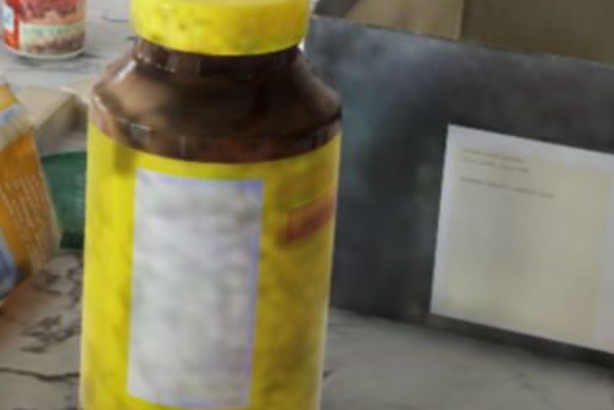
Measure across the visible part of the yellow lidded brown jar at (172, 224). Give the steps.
Real span: about 7.8 cm
Edges: (85, 222), (333, 230)
Span in pixels = sqrt((333 - 85)^2 + (230 - 222)^2) = 248 px
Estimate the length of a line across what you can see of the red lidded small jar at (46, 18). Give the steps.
Real span: about 4.4 cm
Edges: (3, 17), (85, 20)
Span in pixels = sqrt((85 - 3)^2 + (20 - 17)^2) = 82 px
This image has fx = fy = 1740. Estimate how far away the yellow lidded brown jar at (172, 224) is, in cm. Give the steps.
Depth = focal length * real span / span in pixels = 1740 * 7.8 / 248 = 54.7 cm
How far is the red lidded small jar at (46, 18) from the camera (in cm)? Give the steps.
Depth = focal length * real span / span in pixels = 1740 * 4.4 / 82 = 93.4 cm
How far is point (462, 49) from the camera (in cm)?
62.4
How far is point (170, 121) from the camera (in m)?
0.52
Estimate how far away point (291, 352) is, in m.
0.55
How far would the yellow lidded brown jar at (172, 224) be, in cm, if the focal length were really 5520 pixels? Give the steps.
Depth = focal length * real span / span in pixels = 5520 * 7.8 / 248 = 173.6 cm
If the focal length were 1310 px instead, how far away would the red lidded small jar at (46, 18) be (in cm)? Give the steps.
Depth = focal length * real span / span in pixels = 1310 * 4.4 / 82 = 70.3 cm
